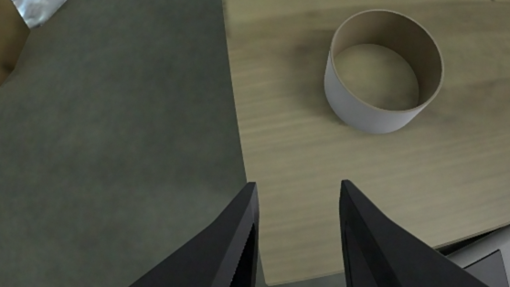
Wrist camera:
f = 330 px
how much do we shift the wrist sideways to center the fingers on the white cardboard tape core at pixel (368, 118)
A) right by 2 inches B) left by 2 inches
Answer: A) right by 2 inches
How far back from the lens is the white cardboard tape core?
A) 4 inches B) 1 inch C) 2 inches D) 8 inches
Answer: D) 8 inches
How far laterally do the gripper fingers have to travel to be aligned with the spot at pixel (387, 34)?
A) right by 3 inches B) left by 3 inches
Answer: A) right by 3 inches
